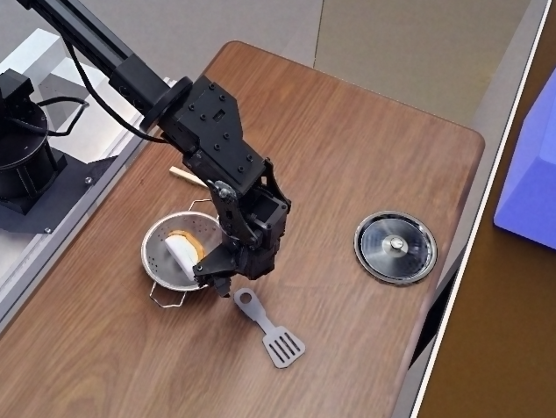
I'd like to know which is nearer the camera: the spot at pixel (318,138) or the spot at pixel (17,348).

The spot at pixel (17,348) is closer.

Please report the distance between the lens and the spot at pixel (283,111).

Depth: 80.2cm.

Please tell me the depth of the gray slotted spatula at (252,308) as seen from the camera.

It's roughly 63.9cm from the lens.

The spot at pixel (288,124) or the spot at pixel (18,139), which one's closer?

The spot at pixel (18,139) is nearer the lens.

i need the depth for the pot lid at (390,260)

It's roughly 68.3cm from the lens.

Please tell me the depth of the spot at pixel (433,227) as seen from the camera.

Roughly 71.4cm from the viewpoint.

